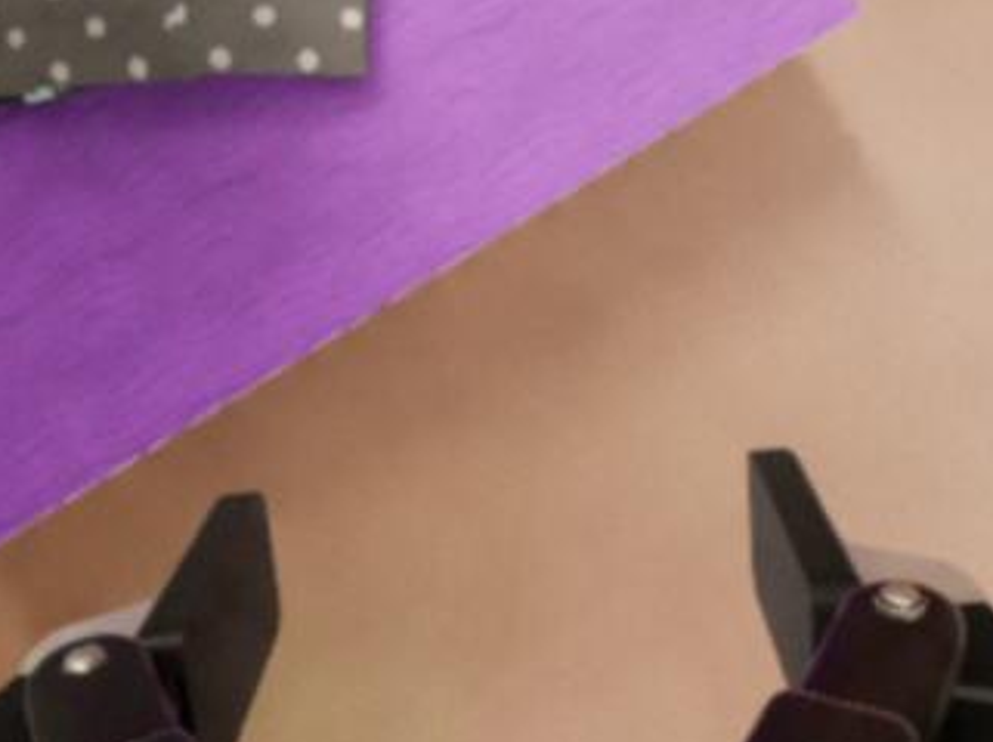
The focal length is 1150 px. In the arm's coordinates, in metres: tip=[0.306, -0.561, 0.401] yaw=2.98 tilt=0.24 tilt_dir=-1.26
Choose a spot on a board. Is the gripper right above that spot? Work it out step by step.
Board: pixel (490, 94)
Spot straight below the gripper: (632, 286)
Error right in the image ≈ -0.050 m
Error up in the image ≈ 0.093 m
Image right, in the arm's axes = (cos(yaw), sin(yaw)) = (cos(2.98), sin(2.98)) = (-0.987, 0.161)
Image up, in the arm's axes = (-sin(yaw), cos(yaw)) = (-0.161, -0.987)
Move = error right × image right + error up × image up = -0.050 × (-0.987, 0.161) + 0.093 × (-0.161, -0.987) = (0.034, -0.100) m
New position = tip + move = (0.306, -0.561) + (0.034, -0.100) = (0.340, -0.661) m
Length of the move = √(0.034² + (-0.100)²) = 0.106 m
Lined up (within 0.02 m)? 0.106 ≥ 0.02, so no
